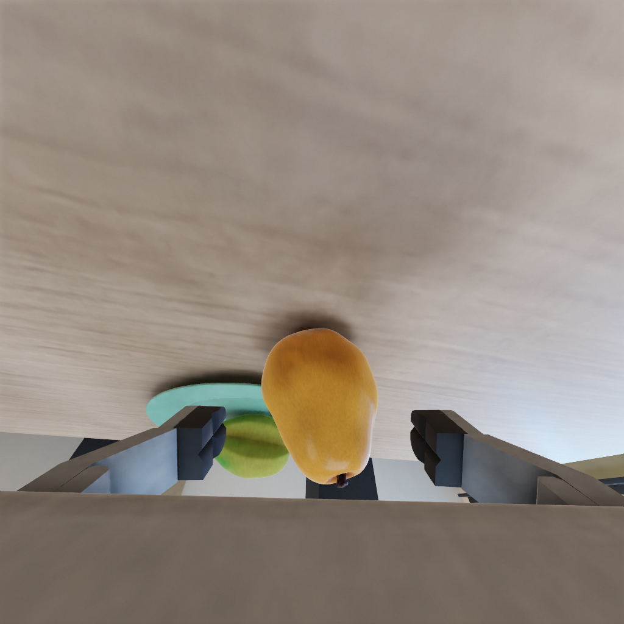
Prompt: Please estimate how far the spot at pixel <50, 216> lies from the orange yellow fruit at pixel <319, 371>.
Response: 14.0 centimeters

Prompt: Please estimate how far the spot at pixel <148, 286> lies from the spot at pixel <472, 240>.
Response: 17.2 centimeters

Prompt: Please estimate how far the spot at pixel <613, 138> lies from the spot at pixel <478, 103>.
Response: 5.1 centimeters

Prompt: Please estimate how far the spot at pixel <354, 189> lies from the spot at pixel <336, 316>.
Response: 7.3 centimeters

